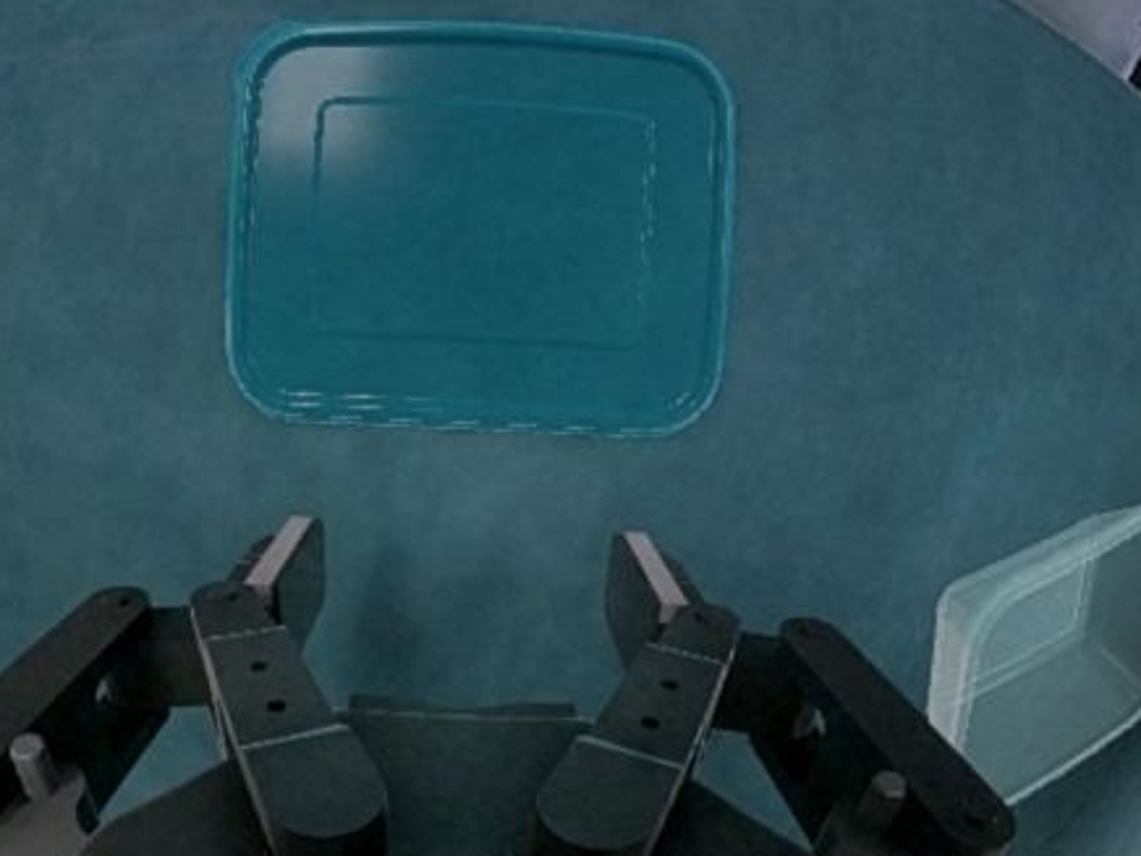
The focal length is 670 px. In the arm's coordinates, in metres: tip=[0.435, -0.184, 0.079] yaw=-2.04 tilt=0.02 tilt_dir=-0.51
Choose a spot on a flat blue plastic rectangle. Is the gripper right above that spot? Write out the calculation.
Flat blue plastic rectangle: pixel (454, 273)
Spot straight below the gripper: (468, 503)
Error right in the picture ≈ -0.007 m
Error up in the picture ≈ 0.066 m
Picture right, in the arm's axes = (cos(yaw), sin(yaw)) = (cos(-2.04), sin(-2.04)) = (-0.452, -0.892)
Picture up, in the arm's axes = (-sin(yaw), cos(yaw)) = (0.892, -0.452)
Move = error right * picture right + error up * picture up = -0.007 * (-0.452, -0.892) + 0.066 * (0.892, -0.452) = (0.062, -0.024) m
New position = tip + move = (0.435, -0.184) + (0.062, -0.024) = (0.497, -0.208) m
Length of the move = sqrt(0.062^2 + (-0.024)^2) = 0.066 m
Lined up (within 0.02 m)? 0.066 >= 0.02, so no
